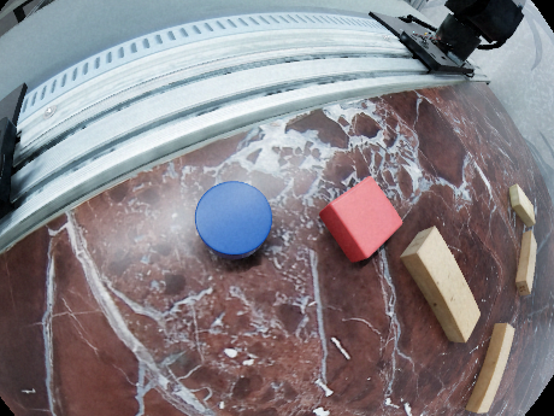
1. How far is the light wood block at 528,215 from where the picture was taken (mm)? Number only.
152
2. How far back from the lens is the red block at 353,214 (mm)? Number only.
97
3. How far would I have to move to get from the light wood block at 528,215 to the plain wood block at 437,277 in a straight line (mm)? Number only.
222
4. Of the spot at 149,361 and the plain wood block at 437,277, which lies nearer to the camera?
spot at 149,361
5. How far away from the viewer does the blue round block at 245,229 sit (mm)? Number only.
86
